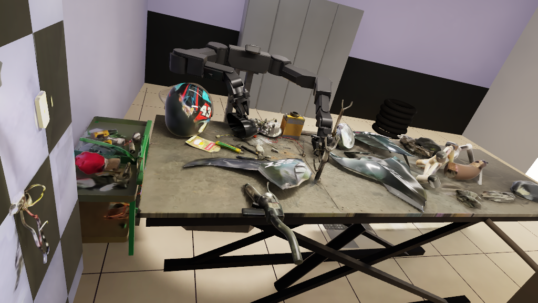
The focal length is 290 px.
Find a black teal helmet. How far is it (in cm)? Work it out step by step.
Location: (186, 119)
Endpoints: (181, 83), (194, 135)
Apparent span = √((194 - 181)² + (135 - 83)²) = 54 px
Physical span ≈ 26.2 cm
Depth = focal length · physical span / apparent span = 290 · 26.2 / 54 = 140.7 cm
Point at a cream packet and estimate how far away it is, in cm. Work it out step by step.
Location: (198, 144)
Endpoints: (188, 139), (220, 149)
Apparent span = √((220 - 188)² + (149 - 139)²) = 34 px
Physical span ≈ 15.8 cm
Depth = focal length · physical span / apparent span = 290 · 15.8 / 34 = 134.8 cm
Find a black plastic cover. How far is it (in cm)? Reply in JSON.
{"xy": [240, 125], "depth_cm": 168.9}
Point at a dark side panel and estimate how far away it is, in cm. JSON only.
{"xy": [387, 171], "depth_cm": 149.7}
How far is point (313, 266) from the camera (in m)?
1.956
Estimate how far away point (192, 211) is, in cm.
101.1
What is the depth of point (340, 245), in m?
1.919
